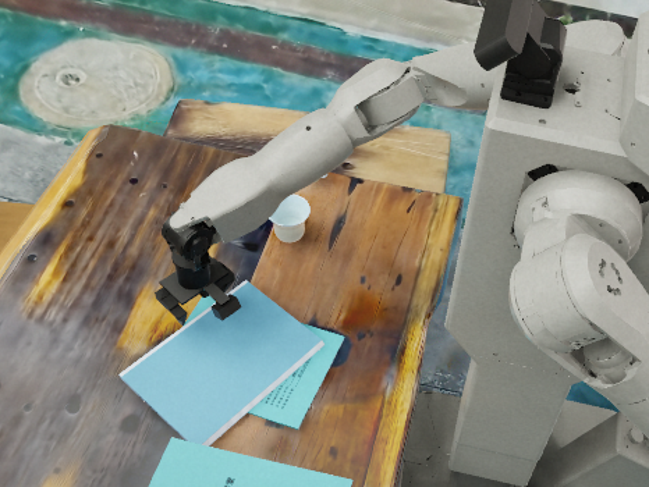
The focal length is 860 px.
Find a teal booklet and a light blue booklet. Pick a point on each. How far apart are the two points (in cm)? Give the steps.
Teal booklet: at (297, 400), depth ≈ 154.0 cm
Light blue booklet: at (241, 355), depth ≈ 158.2 cm
Difference across the image ≈ 13.2 cm
Depth difference = 158.2 − 154.0 = 4.2 cm
Total distance = √(difference across the image² + depth difference²) = √(13.2² + 4.2²) = 13.9 cm
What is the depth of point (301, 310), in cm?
167.7
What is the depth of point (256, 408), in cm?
152.4
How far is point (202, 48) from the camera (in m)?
3.249
